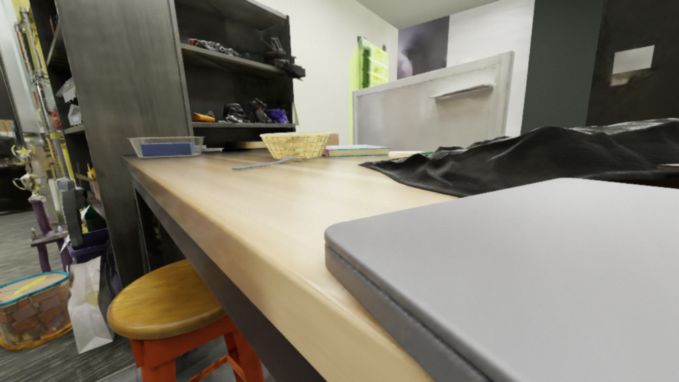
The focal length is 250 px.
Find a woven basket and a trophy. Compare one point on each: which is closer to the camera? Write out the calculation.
Woven basket: pixel (291, 141), depth: about 56.0 cm
Trophy: pixel (44, 223), depth: about 166.2 cm
Compare the depths: 56.0 < 166.2
Closer: woven basket
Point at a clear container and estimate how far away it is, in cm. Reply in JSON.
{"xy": [190, 145], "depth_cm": 76.5}
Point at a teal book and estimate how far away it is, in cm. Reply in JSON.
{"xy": [337, 152], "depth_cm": 64.0}
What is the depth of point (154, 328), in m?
0.505
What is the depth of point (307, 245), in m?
0.126
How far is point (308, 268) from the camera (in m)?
0.104
